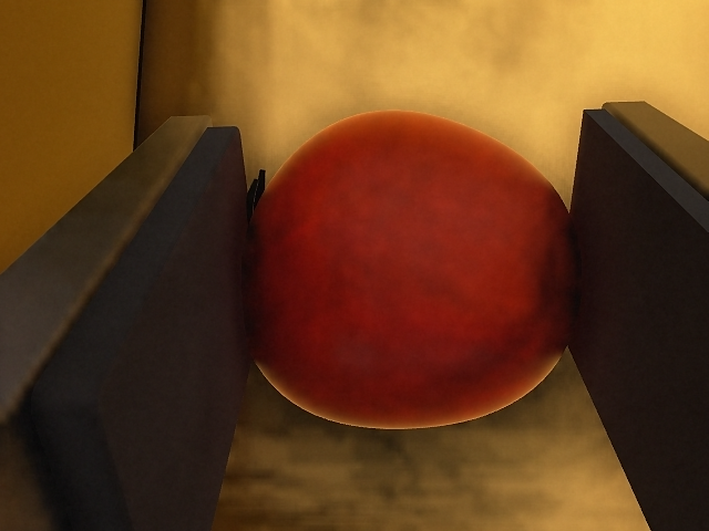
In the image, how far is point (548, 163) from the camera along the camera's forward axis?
0.307ft

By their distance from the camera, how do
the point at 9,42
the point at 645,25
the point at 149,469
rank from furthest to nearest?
the point at 645,25, the point at 9,42, the point at 149,469

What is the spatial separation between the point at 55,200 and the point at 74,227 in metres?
0.032

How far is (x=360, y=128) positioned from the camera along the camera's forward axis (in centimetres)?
6.1

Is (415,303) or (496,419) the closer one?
(415,303)

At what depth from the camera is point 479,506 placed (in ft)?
0.307

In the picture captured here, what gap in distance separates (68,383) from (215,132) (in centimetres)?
3.7

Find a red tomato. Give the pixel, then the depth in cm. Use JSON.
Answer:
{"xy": [415, 323], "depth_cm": 5.6}

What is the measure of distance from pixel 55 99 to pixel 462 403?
0.173ft

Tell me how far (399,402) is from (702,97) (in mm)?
66

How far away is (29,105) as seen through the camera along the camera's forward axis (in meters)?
0.065

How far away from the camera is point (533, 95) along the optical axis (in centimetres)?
9.4

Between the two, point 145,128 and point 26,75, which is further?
point 145,128

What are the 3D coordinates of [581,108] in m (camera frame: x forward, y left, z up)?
(0.094, -0.032, 0.022)

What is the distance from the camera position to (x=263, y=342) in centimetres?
6.3

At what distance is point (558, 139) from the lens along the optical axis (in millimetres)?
94

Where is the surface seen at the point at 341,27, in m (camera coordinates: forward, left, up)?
(0.095, 0.002, 0.034)

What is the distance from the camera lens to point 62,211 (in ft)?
0.242
